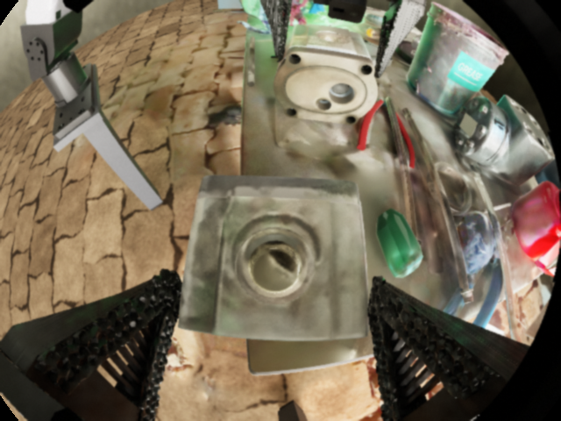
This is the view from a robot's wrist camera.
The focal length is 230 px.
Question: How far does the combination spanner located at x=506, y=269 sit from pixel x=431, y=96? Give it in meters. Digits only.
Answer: 0.254

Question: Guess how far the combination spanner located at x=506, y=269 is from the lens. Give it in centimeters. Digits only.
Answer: 14.5

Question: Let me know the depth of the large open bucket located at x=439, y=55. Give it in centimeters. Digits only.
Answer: 20.7

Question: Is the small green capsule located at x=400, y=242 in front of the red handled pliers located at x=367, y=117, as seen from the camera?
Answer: Yes.

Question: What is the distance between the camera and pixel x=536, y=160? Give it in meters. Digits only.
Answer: 0.152

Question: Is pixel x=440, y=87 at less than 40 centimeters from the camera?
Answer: Yes.

